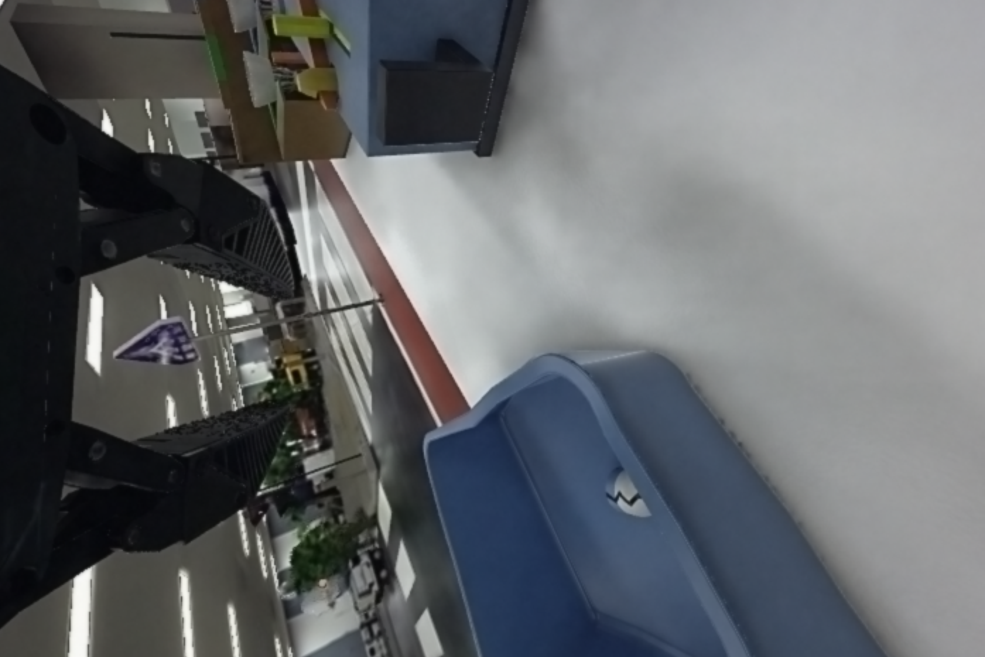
<question>State whether pixel [621, 636] appears left or right of the gripper.</question>
<answer>Right</answer>
<question>How far does the hand need to go straight ahead to be even with the yellow-green rod (cm)?</question>
<answer>8.2 cm</answer>
<question>In the camera's picture, would you move the gripper up or down to point at the yellow-green rod?</question>
<answer>Up</answer>
<question>is pixel [604, 204] more right than the gripper fingers</question>
<answer>Yes</answer>
<question>I need to know whether pixel [598, 211] is less than 10 cm from the hand's fingertips.</question>
<answer>No</answer>
